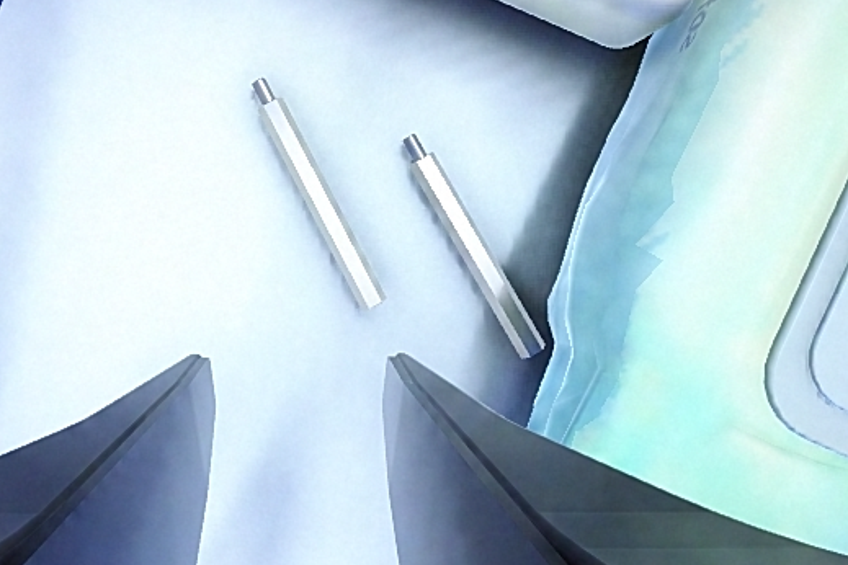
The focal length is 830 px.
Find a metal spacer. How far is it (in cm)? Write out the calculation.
Pixel: (316, 196)
Endpoints: (257, 80), (375, 306)
Size in pixels = √((375 − 257)² + (306 − 80)²) = 255 px
Physical size ≈ 5.0 cm
Depth = focal length × physical size / size in pixels = 830 × 5.0 / 255 = 16.3 cm
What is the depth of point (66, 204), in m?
0.166
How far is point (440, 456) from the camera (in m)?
0.072
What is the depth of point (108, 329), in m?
0.167
